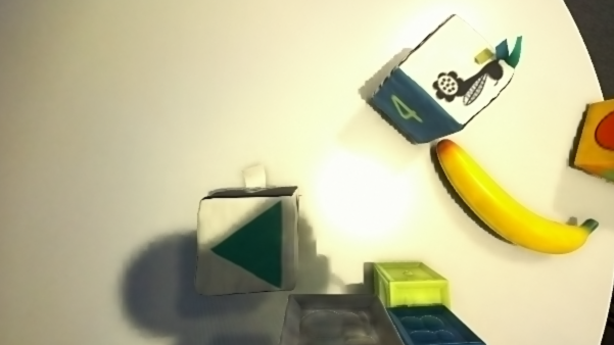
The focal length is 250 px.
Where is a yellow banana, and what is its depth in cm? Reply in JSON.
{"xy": [477, 195], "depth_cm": 25.5}
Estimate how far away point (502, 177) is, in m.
0.288
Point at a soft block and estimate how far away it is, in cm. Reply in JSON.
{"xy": [260, 241], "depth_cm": 19.8}
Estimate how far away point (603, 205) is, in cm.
28.7
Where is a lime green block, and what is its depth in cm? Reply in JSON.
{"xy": [387, 281], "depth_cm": 22.7}
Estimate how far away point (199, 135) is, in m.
0.288
